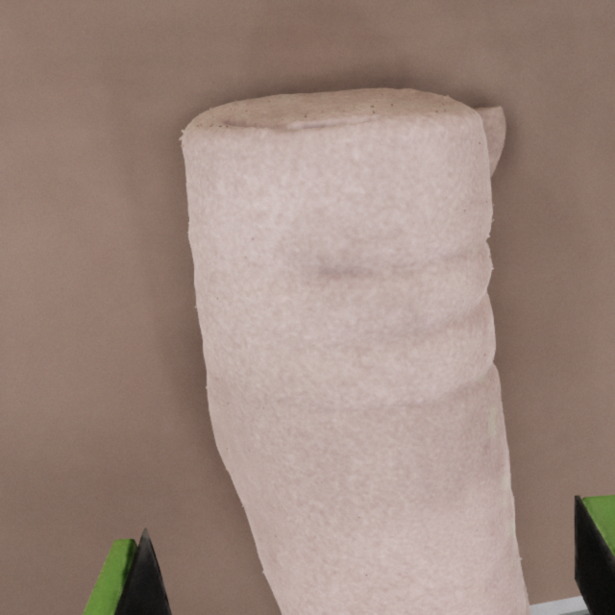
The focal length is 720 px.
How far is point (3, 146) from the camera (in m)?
0.246
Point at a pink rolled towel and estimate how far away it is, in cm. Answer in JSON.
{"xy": [333, 327], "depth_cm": 18.2}
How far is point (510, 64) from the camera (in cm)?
22.7
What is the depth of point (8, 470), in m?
0.295
